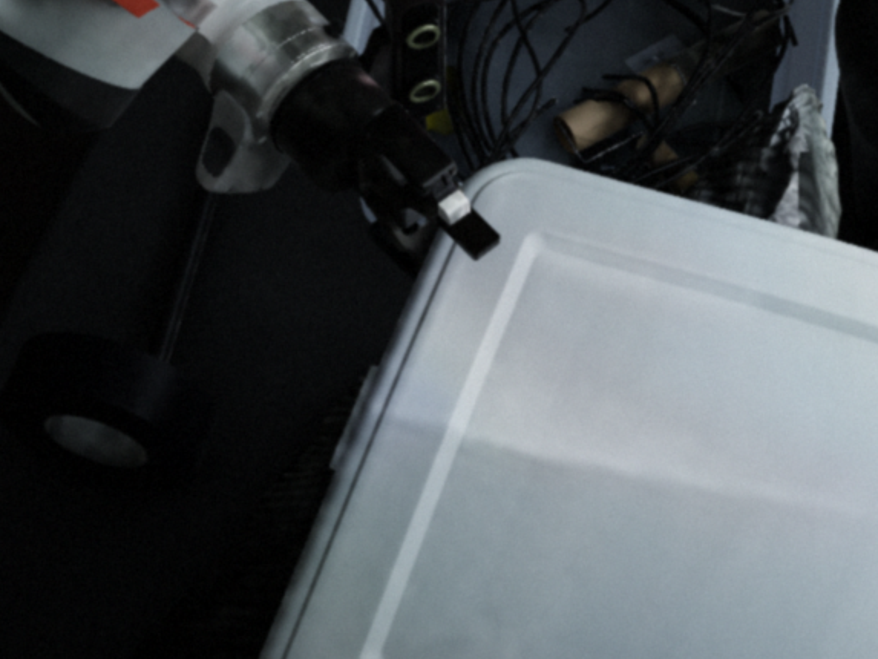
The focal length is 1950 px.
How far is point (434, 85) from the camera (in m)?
1.302
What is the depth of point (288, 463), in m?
1.533
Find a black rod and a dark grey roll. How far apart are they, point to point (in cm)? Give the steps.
Black rod: at (189, 249), depth ~ 159.3 cm
Dark grey roll: at (112, 383), depth ~ 139.0 cm
Offset across the image ~ 9.9 cm
Depth offset = 159.3 - 139.0 = 20.3 cm
Straight-line distance = sqrt(offset across the image**2 + depth offset**2) = sqrt(9.9**2 + 20.3**2) = 22.6 cm
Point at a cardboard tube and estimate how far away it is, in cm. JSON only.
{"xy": [601, 118], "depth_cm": 167.6}
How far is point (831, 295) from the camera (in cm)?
121.6
